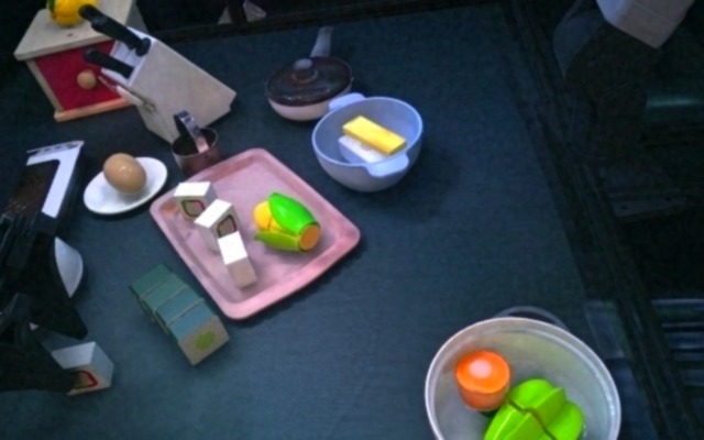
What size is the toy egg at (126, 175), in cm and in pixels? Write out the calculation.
Physical span ≈ 5.3 cm
Endpoints: (108, 157), (141, 190)
Apparent span = √((141 - 108)² + (190 - 157)²) = 47 px
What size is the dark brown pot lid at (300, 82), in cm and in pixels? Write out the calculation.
Physical span ≈ 11.4 cm
Endpoints: (265, 92), (351, 70)
Apparent span = √((351 - 265)² + (92 - 70)²) = 89 px
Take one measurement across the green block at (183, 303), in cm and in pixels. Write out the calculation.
Physical span ≈ 3.9 cm
Endpoints: (162, 325), (196, 291)
Apparent span = √((196 - 162)² + (325 - 291)²) = 48 px
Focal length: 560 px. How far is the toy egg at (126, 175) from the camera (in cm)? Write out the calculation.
Depth = focal length × physical span / apparent span = 560 × 5.3 / 47 = 63.1 cm
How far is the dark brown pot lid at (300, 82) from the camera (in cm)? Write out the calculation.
Depth = focal length × physical span / apparent span = 560 × 11.4 / 89 = 71.7 cm
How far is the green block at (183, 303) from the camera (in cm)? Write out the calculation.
Depth = focal length × physical span / apparent span = 560 × 3.9 / 48 = 45.5 cm
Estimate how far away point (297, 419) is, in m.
0.426
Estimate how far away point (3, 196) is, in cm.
34.5
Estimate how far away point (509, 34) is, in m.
0.792
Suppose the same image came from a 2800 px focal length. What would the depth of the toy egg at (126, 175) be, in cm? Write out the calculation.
Depth = focal length × physical span / apparent span = 2800 × 5.3 / 47 = 315.7 cm
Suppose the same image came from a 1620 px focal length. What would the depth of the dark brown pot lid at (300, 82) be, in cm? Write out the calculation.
Depth = focal length × physical span / apparent span = 1620 × 11.4 / 89 = 207.5 cm
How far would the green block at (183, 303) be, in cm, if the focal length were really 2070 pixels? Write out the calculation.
Depth = focal length × physical span / apparent span = 2070 × 3.9 / 48 = 168.2 cm
